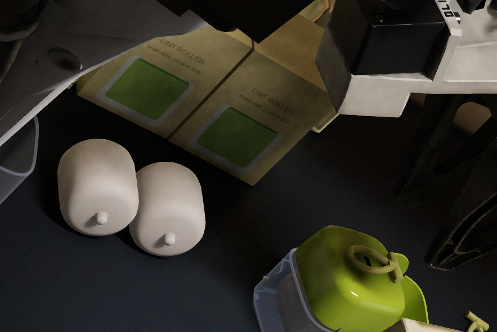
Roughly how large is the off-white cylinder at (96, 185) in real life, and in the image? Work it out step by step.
Real span ≈ 4.1 cm
Opposite edges: (92, 138), (102, 235)
Span in the image = √((102 - 92)² + (235 - 138)²) = 98 px
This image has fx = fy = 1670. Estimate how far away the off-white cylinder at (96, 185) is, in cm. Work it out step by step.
Depth = focal length · real span / span in the image = 1670 · 4.1 / 98 = 69.9 cm
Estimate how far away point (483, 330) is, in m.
0.858
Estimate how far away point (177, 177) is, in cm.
71.6
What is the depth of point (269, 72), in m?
0.762
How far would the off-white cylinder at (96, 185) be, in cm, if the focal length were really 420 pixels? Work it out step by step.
Depth = focal length · real span / span in the image = 420 · 4.1 / 98 = 17.6 cm
